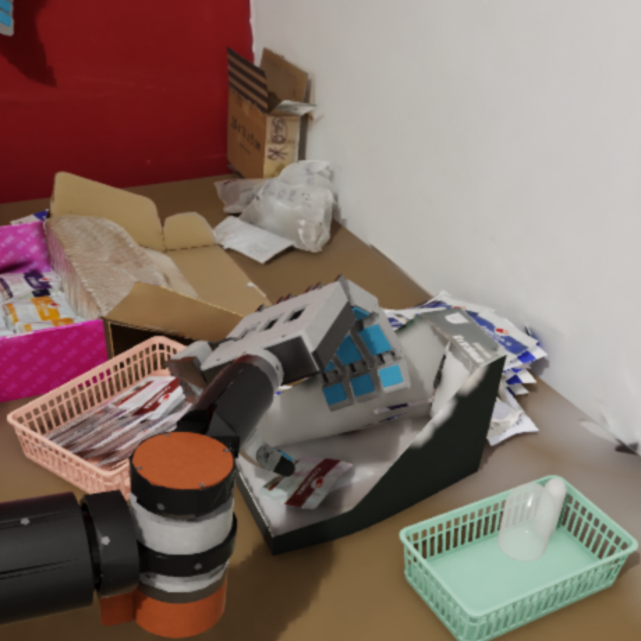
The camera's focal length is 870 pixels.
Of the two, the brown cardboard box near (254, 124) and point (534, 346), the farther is the brown cardboard box near (254, 124).
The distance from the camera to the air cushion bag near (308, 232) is 1415 millimetres.
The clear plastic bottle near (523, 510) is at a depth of 789 millimetres.
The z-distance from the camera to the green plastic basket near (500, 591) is 780 millimetres.
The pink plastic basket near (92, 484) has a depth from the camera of 872 millimetres.
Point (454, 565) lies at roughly 809 millimetres from the camera.
